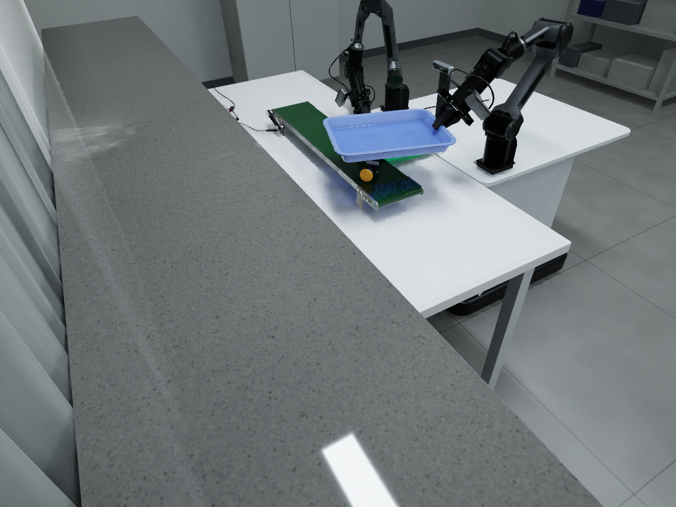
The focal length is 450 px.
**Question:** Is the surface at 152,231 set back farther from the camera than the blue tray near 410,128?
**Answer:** No.

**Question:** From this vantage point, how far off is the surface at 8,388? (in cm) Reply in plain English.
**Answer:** I'd estimate 59.8 cm.

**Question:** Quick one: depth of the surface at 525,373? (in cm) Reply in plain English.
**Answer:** Roughly 171.0 cm.

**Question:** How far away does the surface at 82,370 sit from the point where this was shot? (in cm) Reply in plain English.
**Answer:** The depth is 76.7 cm.

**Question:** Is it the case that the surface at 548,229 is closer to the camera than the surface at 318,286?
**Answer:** No.

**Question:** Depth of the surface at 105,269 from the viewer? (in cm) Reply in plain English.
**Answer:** The depth is 96.9 cm.

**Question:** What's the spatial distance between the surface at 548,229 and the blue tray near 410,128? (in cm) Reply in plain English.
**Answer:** 46.8 cm

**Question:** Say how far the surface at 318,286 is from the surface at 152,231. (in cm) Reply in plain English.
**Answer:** Close to 45.4 cm.

